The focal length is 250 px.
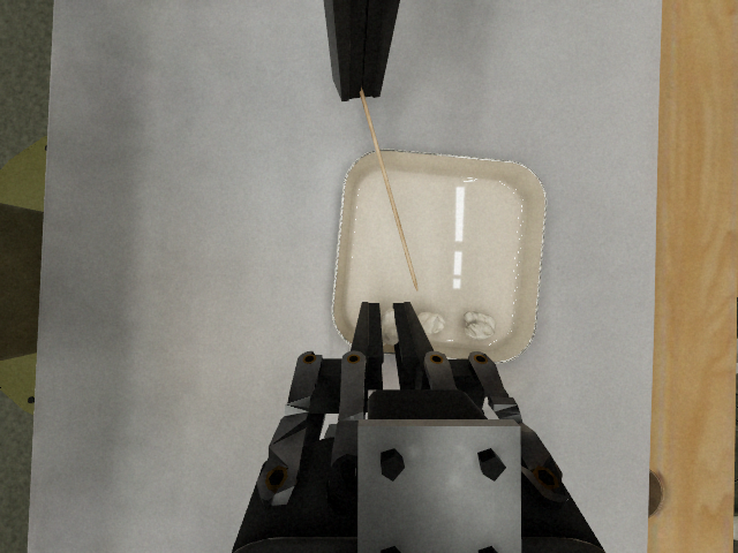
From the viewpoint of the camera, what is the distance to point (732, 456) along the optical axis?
22.5cm

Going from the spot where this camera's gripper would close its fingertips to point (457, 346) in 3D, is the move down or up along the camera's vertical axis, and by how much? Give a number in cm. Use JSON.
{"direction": "down", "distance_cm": 2.6}

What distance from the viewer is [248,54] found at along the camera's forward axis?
0.204 metres

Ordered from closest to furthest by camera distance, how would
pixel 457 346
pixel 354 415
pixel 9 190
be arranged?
pixel 354 415
pixel 457 346
pixel 9 190

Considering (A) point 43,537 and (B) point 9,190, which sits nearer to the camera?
(A) point 43,537

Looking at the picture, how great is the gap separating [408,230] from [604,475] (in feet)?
0.830

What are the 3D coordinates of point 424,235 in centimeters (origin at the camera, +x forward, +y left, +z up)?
(20.0, -4.5, 3.3)

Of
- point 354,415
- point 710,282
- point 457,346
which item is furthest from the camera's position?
point 710,282

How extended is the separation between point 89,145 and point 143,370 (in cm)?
18.7

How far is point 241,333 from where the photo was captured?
202 mm

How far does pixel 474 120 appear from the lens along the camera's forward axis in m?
0.204

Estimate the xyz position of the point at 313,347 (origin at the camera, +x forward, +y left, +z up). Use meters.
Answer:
(0.202, 0.045, -0.057)

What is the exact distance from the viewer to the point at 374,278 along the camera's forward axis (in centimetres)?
20.0

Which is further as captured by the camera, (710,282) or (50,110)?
(710,282)

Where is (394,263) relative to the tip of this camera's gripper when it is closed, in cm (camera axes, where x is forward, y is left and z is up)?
(2.7, -0.9, 3.9)

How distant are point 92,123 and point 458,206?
30.3 centimetres

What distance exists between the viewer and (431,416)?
4.7cm

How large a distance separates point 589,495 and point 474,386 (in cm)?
20.5

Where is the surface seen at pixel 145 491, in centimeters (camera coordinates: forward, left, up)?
(20.0, 17.9, -17.2)

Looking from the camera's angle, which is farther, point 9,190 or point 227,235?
point 9,190

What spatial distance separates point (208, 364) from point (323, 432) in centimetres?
10.8

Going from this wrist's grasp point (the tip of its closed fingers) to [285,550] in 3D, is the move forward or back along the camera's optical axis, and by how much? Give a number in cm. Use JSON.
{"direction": "back", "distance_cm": 11.9}

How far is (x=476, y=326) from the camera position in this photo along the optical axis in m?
0.183

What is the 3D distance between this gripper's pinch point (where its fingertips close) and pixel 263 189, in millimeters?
142

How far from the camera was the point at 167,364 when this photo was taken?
20.1 centimetres

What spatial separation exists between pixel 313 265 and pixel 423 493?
176 millimetres

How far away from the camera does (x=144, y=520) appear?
0.200 m
